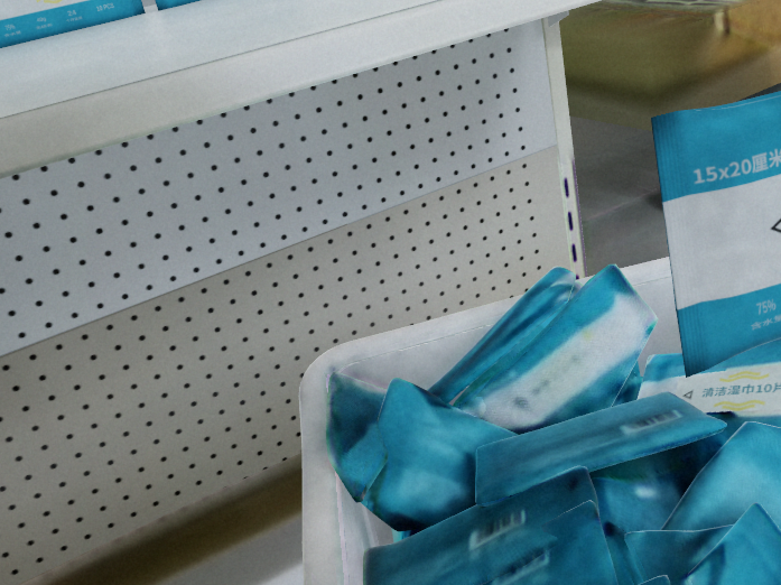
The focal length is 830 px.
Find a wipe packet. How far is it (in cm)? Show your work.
Location: (570, 445)
Edges: (475, 478), (699, 409)
Size in pixels = √((699 − 475)² + (478 − 409)²) = 234 px
True size ≈ 11.6 cm
Depth = focal length × true size ÷ size in pixels = 830 × 11.6 ÷ 234 = 41.1 cm
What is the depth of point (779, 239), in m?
0.264
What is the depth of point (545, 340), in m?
0.479
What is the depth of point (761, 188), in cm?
25.7
